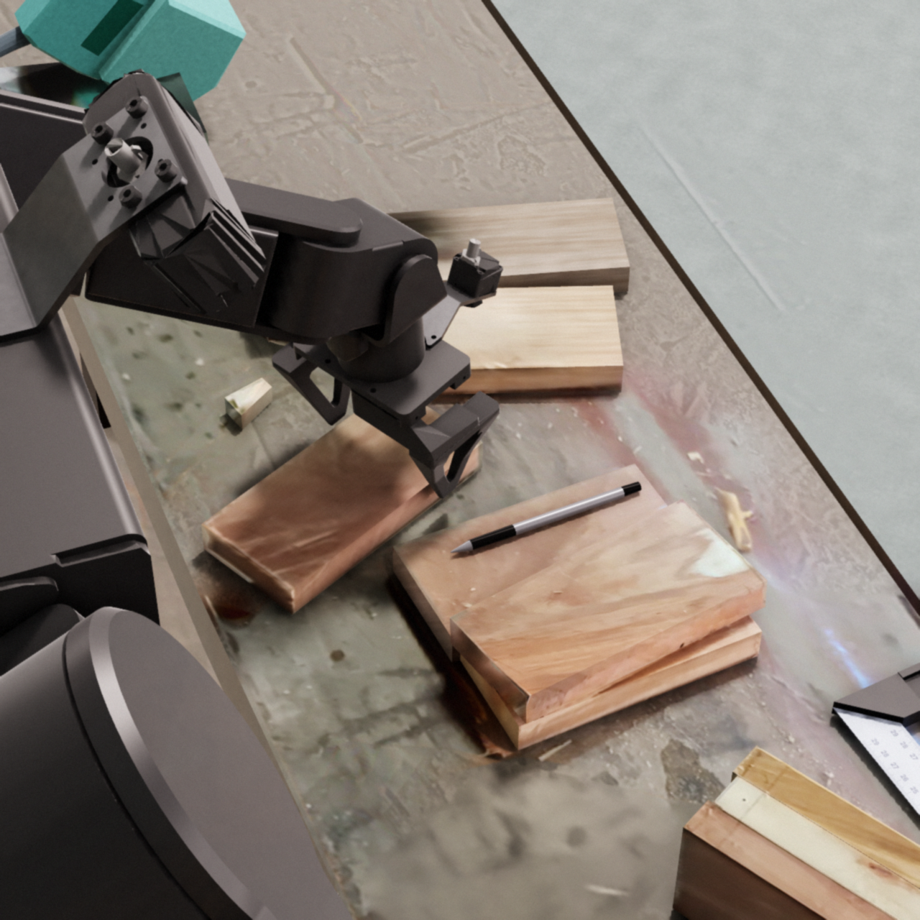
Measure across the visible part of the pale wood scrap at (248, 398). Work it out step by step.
Actual span ≈ 3.5 cm
Opposite edges: (230, 416), (266, 381)
Span in pixels = √((266 − 230)² + (416 − 381)²) = 50 px
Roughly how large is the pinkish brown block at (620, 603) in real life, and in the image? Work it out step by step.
Actual span ≈ 18.5 cm
Opposite edges: (480, 674), (733, 547)
Span in pixels = √((733 − 480)² + (674 − 547)²) = 283 px
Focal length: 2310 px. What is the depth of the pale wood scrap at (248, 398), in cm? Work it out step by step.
Depth = focal length × actual span / span in pixels = 2310 × 3.5 / 50 = 161.7 cm
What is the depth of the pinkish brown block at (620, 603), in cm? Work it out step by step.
Depth = focal length × actual span / span in pixels = 2310 × 18.5 / 283 = 151.0 cm
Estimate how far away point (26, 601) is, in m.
0.716
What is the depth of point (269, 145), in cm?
182.3
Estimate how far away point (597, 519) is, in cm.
151.1
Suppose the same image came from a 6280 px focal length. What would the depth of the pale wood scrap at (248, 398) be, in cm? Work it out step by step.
Depth = focal length × actual span / span in pixels = 6280 × 3.5 / 50 = 439.6 cm
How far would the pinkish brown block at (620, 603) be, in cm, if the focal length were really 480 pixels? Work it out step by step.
Depth = focal length × actual span / span in pixels = 480 × 18.5 / 283 = 31.4 cm
